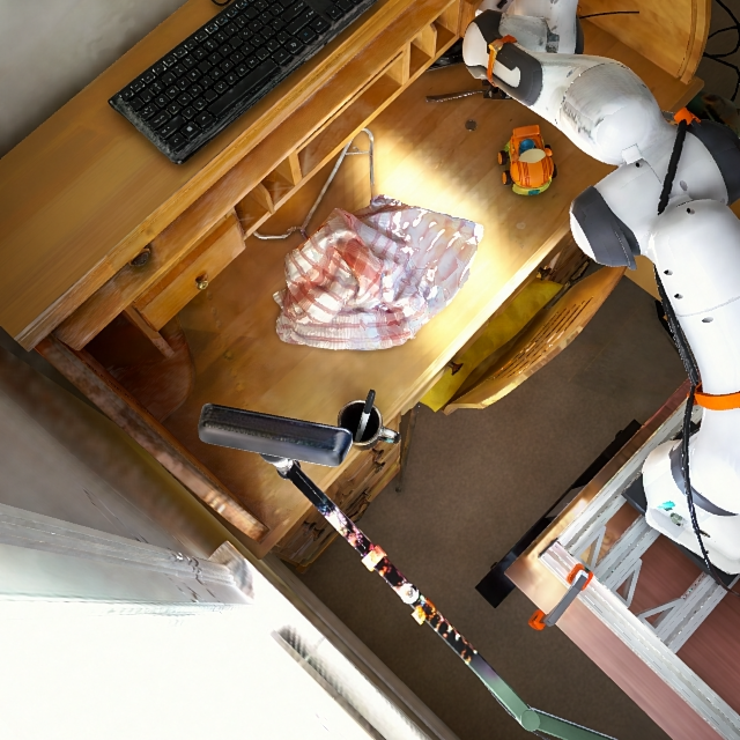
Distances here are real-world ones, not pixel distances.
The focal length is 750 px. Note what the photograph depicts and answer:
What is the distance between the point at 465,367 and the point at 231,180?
727 mm

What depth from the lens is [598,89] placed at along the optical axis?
90.6cm

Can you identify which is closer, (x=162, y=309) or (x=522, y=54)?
(x=522, y=54)

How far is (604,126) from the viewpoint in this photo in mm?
889

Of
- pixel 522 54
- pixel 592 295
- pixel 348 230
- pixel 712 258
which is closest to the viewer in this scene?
pixel 712 258

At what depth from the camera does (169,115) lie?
97.6 cm

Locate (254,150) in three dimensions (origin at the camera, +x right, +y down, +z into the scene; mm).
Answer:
(-159, -303, 1030)

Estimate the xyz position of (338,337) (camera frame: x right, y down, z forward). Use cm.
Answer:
(-5.6, -5.8, 131.4)

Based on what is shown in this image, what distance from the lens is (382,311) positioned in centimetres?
133.3

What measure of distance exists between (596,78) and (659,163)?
0.457ft

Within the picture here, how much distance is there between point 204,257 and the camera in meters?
1.14

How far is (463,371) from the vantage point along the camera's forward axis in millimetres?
1577

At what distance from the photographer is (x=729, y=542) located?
3.650 feet

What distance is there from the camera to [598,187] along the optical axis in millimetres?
916

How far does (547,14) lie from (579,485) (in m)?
1.13

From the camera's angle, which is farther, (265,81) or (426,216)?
(426,216)

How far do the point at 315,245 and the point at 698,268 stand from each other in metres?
0.62
